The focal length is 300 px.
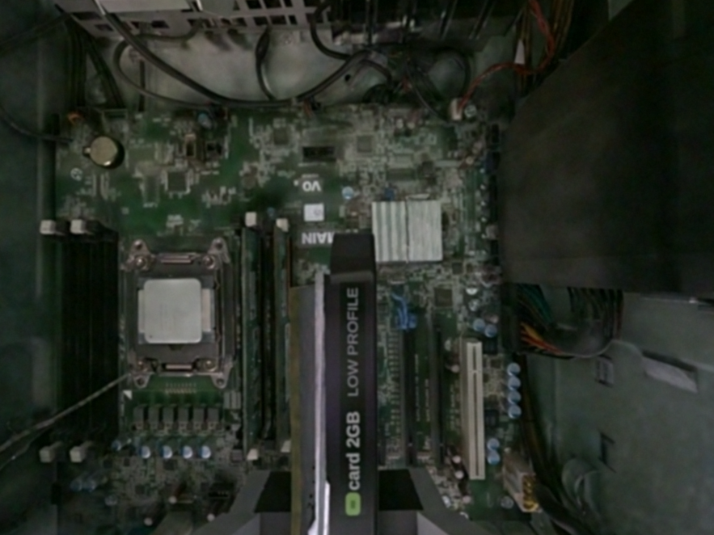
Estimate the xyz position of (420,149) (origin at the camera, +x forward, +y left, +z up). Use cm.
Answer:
(20.9, -4.3, 8.1)

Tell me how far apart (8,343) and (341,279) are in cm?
24.8

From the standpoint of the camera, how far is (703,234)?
8.6 centimetres

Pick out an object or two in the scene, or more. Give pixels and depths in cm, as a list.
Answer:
- graphics card [331, 362]: 5.6 cm
- green memory stick [251, 335]: 18.3 cm
- silver cpu [162, 312]: 19.5 cm

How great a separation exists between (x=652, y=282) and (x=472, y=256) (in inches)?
4.39

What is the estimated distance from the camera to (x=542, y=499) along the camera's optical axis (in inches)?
6.40

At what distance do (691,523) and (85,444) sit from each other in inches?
12.21

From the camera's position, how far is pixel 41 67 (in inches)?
7.76

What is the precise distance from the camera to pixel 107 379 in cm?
20.1

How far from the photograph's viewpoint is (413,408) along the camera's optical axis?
0.645 ft

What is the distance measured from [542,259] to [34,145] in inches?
12.49

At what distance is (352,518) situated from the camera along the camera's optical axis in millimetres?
55

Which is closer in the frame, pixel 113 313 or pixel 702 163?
pixel 702 163

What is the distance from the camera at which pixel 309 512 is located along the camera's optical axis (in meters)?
0.063

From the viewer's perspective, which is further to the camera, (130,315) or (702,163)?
(130,315)

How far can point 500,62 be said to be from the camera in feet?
0.718

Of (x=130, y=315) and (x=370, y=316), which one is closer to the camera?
(x=370, y=316)

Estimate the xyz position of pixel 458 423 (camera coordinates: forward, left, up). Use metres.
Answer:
(0.207, -0.068, -0.105)
